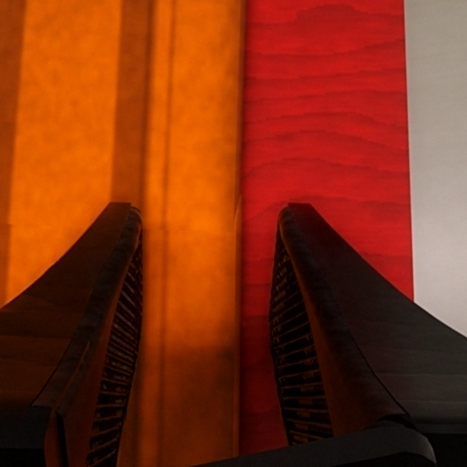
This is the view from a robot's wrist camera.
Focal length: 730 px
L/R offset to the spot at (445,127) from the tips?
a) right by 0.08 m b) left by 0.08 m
a

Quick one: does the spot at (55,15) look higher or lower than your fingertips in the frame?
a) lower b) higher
b

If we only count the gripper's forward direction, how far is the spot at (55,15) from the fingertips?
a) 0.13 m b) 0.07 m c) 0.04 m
c

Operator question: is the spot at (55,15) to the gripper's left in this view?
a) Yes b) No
a

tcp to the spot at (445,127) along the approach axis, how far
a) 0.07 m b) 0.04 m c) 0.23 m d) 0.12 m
d

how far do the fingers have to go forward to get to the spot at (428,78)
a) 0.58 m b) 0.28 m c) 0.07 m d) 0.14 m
d

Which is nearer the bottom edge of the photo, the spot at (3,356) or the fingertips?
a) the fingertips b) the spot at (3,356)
b

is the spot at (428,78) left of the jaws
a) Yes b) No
b

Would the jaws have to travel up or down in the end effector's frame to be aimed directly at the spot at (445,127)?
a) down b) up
a

